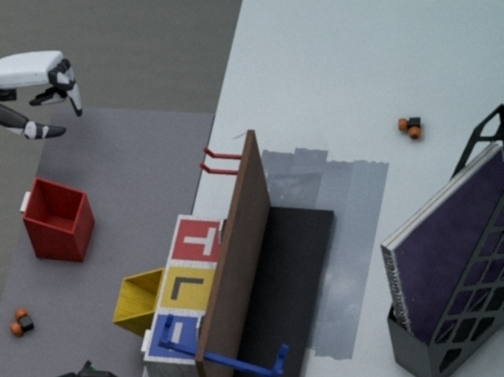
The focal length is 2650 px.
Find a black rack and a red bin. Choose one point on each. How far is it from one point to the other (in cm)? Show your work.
Black rack: pixel (418, 362), depth ≈ 346.3 cm
Red bin: pixel (48, 217), depth ≈ 377.9 cm
Difference across the image ≈ 51.9 cm
Depth difference = 377.9 − 346.3 = 31.6 cm
Straight-line distance = √(difference across the image² + depth difference²) = √(51.9² + 31.6²) = 60.8 cm
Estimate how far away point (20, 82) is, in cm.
371.1
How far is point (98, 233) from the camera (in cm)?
375.8
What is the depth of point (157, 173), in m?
3.795
